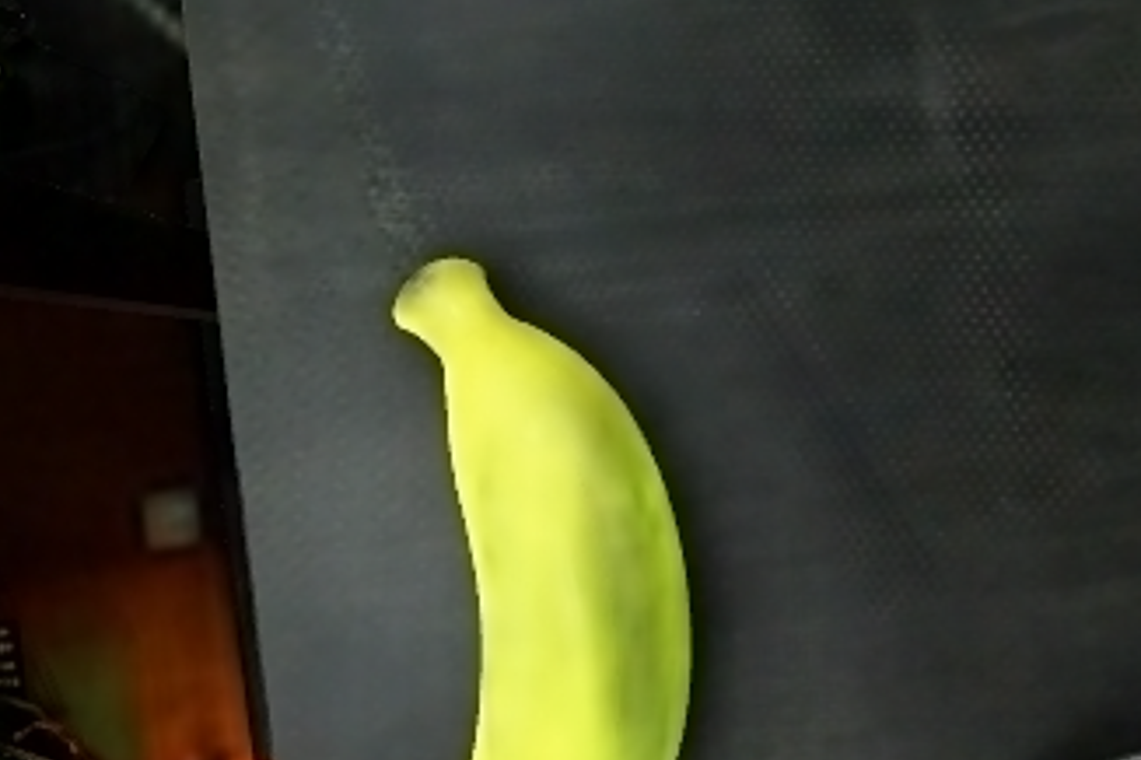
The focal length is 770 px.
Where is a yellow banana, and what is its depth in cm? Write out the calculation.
Position in the image: (547, 502)
Edge pixels: (479, 597), (685, 574)
Span in the image = sqrt((685 - 479)^2 + (597 - 574)^2) = 207 px
Physical span ≈ 2.8 cm
Depth = focal length * physical span / span in the image = 770 * 2.8 / 207 = 10.4 cm
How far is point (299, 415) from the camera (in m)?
0.130
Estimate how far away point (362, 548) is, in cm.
12.8
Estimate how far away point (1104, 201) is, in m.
0.132
